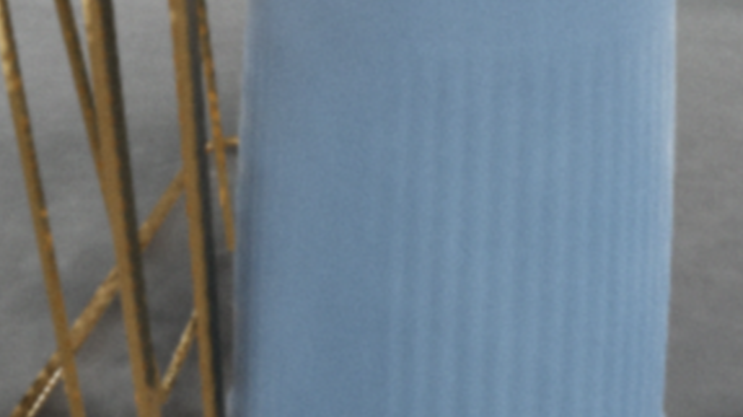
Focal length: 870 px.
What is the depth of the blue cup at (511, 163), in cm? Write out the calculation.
Actual span ≈ 6.3 cm
Opposite edges: (238, 159), (672, 166)
Span in the image = √((672 − 238)² + (166 − 159)²) = 434 px
Depth = focal length × actual span / span in the image = 870 × 6.3 / 434 = 12.6 cm
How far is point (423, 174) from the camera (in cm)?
11.5
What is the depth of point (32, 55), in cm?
50.4
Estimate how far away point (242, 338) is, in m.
0.151
